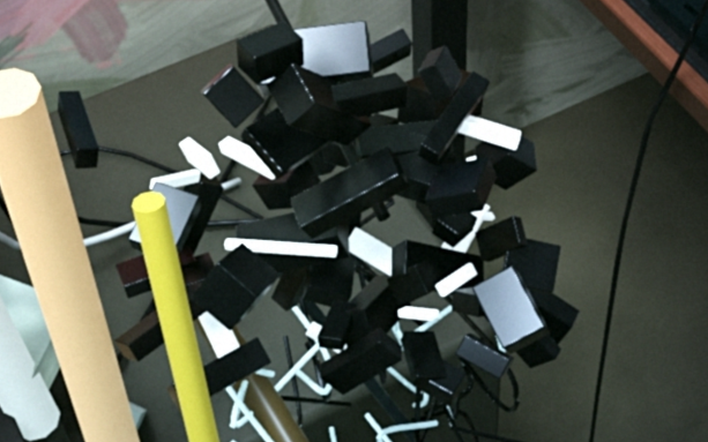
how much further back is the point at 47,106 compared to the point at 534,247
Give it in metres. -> around 0.85 m
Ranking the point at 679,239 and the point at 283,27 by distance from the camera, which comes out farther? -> the point at 679,239
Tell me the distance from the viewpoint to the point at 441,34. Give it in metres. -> around 1.78 m
